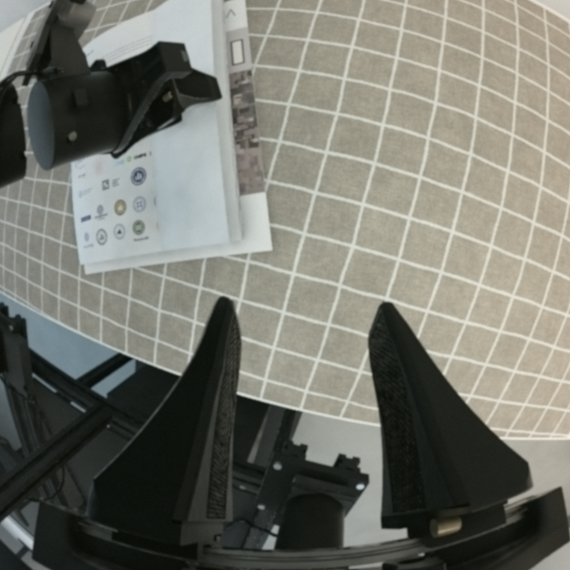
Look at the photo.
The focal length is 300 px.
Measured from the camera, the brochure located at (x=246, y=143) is 10.3 in away.
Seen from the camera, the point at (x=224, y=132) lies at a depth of 10.0 in.
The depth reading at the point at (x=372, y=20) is 8.4 in.
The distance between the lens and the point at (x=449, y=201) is 9.5 in.
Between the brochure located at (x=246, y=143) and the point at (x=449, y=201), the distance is 7.7 in.
